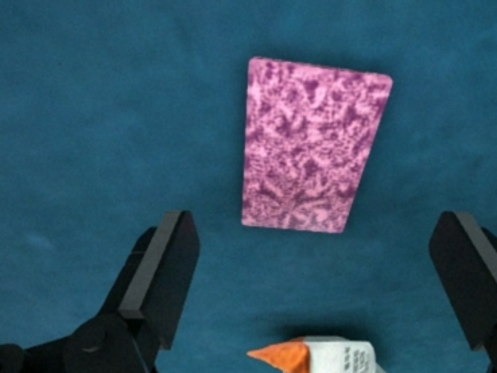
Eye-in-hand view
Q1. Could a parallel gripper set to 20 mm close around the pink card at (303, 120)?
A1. no

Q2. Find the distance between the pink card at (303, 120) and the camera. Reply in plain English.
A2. It's 127 mm away.

